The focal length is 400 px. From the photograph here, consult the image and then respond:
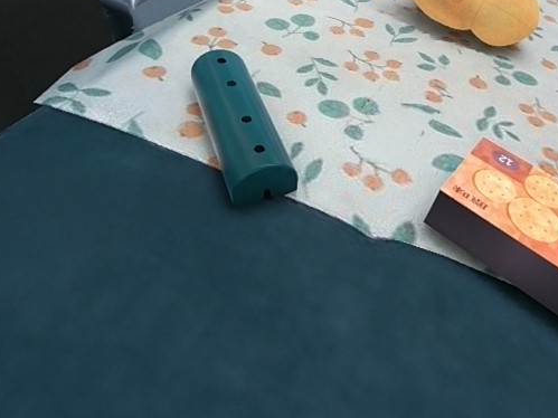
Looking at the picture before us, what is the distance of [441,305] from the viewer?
31.1 centimetres

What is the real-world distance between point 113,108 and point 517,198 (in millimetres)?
391

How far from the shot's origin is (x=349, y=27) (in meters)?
0.545

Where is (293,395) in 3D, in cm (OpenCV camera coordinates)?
(1.4, 12.0, 28.1)

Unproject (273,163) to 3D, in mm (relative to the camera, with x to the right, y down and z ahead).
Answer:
(-1, -39, 335)

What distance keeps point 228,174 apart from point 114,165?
0.354 feet

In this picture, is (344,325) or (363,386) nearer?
(363,386)

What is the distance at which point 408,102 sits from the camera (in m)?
0.453

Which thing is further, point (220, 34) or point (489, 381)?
point (220, 34)

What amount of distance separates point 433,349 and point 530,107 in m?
0.357

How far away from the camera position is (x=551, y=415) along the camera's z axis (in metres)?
0.264

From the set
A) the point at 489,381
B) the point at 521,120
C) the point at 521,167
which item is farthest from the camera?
the point at 521,120

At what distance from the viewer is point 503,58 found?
519 millimetres

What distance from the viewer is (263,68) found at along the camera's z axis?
0.480 metres

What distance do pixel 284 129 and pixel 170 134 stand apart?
0.356 feet

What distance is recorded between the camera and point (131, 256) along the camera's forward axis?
1.118 feet

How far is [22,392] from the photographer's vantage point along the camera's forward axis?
0.290 metres
